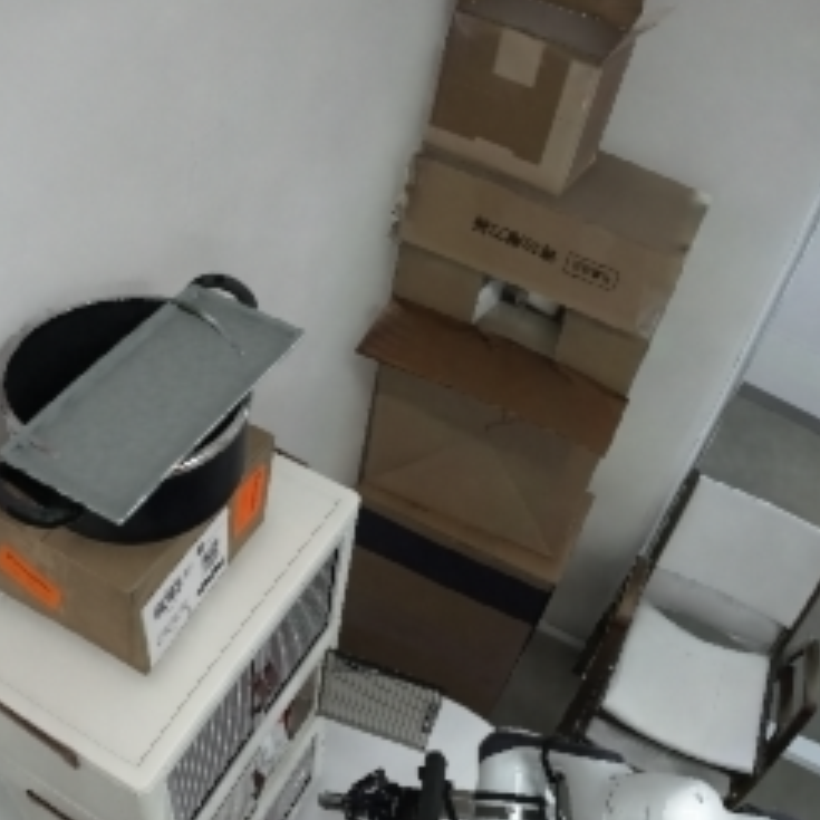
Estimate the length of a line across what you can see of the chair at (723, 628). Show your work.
Actual size ~ 66.5 cm
Opposite edges: (666, 749), (780, 509)
Size in the image = sqrt((780 - 666)**2 + (749 - 509)**2) = 266 px
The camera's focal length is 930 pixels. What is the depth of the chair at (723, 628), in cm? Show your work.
Depth = focal length * actual size / size in the image = 930 * 66.5 / 266 = 232.5 cm
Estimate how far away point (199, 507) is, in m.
0.841
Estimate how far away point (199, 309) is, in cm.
89.3
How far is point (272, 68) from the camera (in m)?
1.053
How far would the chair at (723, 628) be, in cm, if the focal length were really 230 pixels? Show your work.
Depth = focal length * actual size / size in the image = 230 * 66.5 / 266 = 57.5 cm
